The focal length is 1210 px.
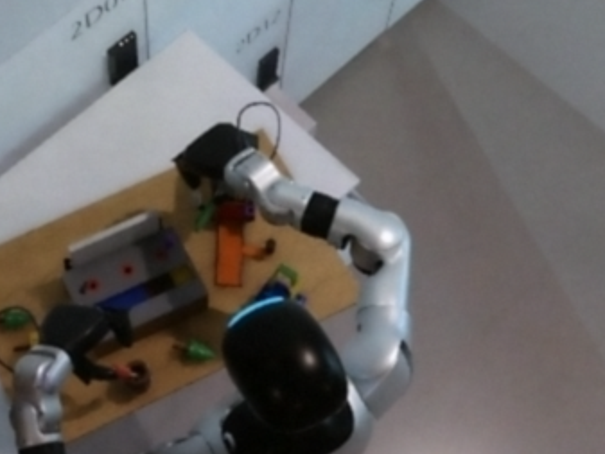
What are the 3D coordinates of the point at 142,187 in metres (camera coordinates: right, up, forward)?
(-0.254, 0.063, 1.909)

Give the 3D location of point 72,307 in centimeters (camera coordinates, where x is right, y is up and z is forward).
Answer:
(-30.2, -10.6, 157.2)

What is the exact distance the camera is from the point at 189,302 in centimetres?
176.2

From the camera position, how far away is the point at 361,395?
4.712 feet

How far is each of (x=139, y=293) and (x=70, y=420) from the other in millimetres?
212

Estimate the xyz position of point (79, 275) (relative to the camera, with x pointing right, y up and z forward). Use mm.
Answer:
(-328, -71, 1764)

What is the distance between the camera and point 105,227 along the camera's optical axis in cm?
187.4

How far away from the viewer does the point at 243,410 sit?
1405mm

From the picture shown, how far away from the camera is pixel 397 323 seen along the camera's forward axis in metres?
1.482

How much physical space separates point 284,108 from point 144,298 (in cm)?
50.3

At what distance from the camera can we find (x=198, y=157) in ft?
5.431

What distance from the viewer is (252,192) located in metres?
1.602

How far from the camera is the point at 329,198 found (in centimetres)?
158.5

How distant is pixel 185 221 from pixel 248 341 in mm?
660

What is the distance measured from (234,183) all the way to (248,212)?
220 millimetres

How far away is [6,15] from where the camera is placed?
166.8cm
